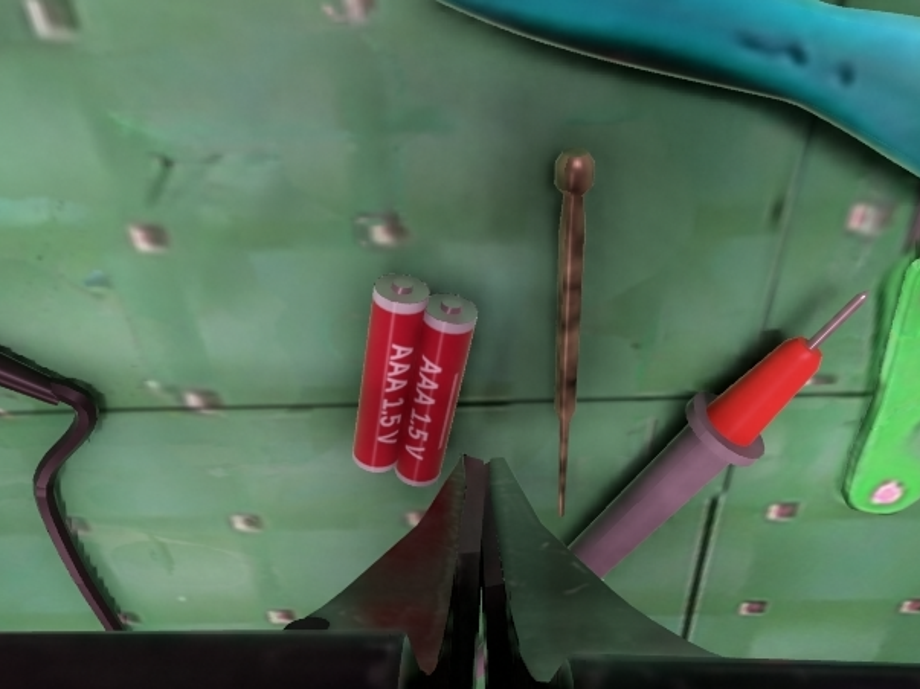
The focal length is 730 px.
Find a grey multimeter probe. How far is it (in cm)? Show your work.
Pixel: (775, 378)
Edge pixels: (695, 396), (758, 458)
Apparent span = sqrt((758 - 695)^2 + (458 - 396)^2) = 88 px
Real span ≈ 1.6 cm
Distance = focal length * real span / apparent span = 730 * 1.6 / 88 = 13.3 cm
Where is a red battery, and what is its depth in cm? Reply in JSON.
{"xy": [432, 419], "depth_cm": 14.2}
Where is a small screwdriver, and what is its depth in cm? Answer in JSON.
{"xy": [568, 173], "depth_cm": 11.5}
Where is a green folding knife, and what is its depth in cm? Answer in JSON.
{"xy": [884, 465], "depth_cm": 15.5}
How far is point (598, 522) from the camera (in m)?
0.16
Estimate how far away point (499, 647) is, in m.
0.08
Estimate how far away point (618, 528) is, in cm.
15.8
